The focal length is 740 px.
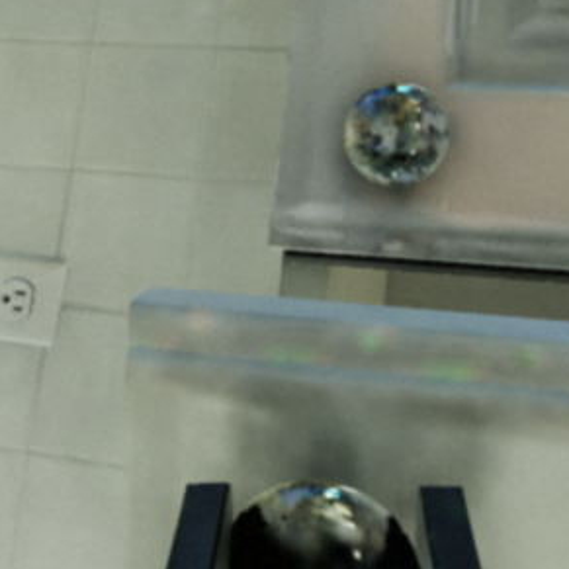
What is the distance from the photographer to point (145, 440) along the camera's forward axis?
0.154 metres

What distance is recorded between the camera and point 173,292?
16.2cm

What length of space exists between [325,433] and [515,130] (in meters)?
0.142

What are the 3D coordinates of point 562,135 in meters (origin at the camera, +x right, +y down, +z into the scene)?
(0.092, -0.049, 0.237)

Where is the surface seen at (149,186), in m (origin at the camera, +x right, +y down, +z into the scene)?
(-0.109, -0.081, 0.602)

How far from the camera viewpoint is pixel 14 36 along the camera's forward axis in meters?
0.633

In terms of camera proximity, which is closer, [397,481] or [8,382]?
[397,481]

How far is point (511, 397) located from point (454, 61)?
151 mm

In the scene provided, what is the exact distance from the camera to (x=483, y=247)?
24.6 cm

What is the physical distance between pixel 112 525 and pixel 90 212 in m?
0.239

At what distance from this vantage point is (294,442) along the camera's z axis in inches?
5.76

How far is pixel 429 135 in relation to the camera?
22.4cm

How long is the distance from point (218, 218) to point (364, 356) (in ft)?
1.496

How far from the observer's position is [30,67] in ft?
2.062

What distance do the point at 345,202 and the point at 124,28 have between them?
0.437m

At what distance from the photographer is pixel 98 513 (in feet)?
1.971

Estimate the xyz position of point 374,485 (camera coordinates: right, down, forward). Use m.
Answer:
(0.017, 0.036, 0.145)

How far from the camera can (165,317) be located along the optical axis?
15.1 centimetres
